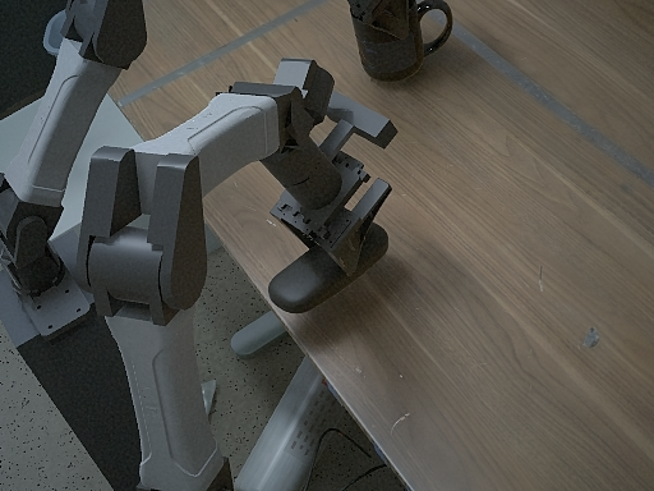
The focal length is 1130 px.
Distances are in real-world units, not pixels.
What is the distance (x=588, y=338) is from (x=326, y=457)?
3.526ft

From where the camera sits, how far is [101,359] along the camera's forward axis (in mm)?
1514

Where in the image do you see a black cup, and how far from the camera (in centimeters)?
(373, 45), 154.6 centimeters

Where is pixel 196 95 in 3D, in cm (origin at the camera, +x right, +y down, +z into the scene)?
(-19.4, -22.2, 167.5)

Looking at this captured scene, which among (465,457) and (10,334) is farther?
(10,334)

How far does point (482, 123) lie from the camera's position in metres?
1.514

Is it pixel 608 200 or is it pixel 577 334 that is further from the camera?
pixel 608 200

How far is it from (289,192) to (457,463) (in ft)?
1.113

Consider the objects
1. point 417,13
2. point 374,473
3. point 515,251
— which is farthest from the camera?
point 374,473

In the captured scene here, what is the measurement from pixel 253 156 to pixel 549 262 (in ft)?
1.456

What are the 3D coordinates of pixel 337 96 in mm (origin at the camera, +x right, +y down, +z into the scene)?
(12, -166, 1261)

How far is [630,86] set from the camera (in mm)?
1503

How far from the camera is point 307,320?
53.28 inches

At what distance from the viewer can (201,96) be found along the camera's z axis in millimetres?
1671

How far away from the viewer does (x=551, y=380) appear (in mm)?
1230

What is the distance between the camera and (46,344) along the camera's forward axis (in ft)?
4.744

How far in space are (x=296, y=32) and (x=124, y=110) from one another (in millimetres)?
287

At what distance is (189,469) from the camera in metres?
1.019
